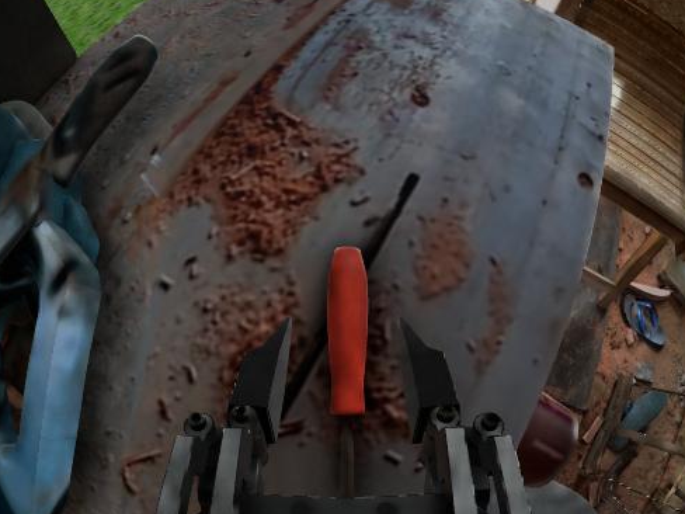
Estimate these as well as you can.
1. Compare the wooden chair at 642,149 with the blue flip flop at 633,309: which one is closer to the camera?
I'd say the wooden chair.
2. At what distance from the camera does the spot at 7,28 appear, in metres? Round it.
Its depth is about 0.19 metres.
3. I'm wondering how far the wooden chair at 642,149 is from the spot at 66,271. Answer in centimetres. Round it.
Best guess: 118 centimetres.
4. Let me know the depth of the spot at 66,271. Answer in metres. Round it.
Roughly 0.16 metres.
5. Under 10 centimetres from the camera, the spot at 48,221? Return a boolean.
False
